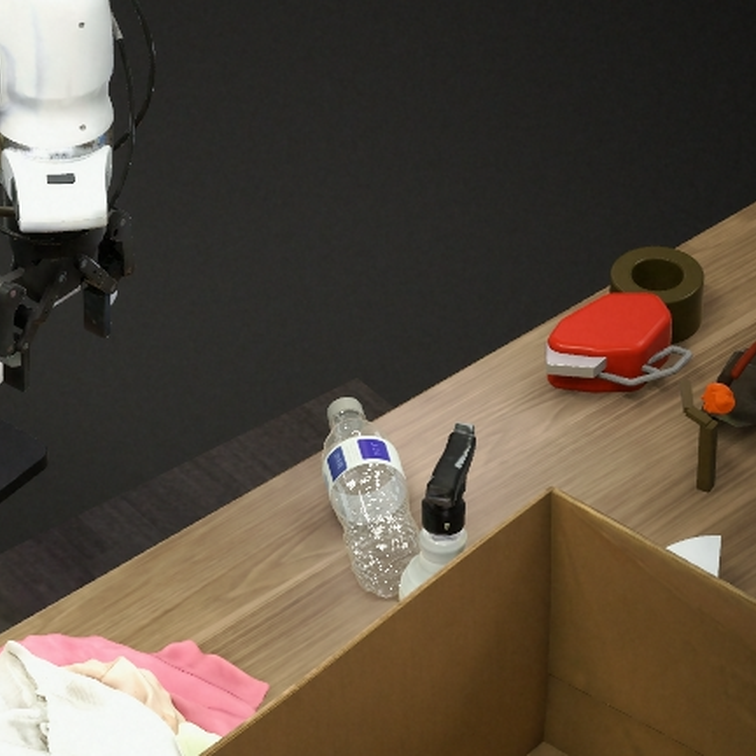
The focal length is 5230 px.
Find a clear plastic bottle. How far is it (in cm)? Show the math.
Pixel: (378, 482)
Opposite edges: (336, 512), (407, 490)
Span in the image = √((407 − 336)² + (512 − 490)²) = 74 px
Actual span ≈ 6.1 cm
Depth = focal length × actual span / span in the image = 5230 × 6.1 / 74 = 431.1 cm
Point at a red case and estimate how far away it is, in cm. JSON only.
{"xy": [643, 284], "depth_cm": 449.0}
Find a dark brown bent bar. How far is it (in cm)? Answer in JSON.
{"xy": [707, 450], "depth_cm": 428.0}
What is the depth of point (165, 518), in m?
5.356
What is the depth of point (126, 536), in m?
5.336
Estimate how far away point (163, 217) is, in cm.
575.4
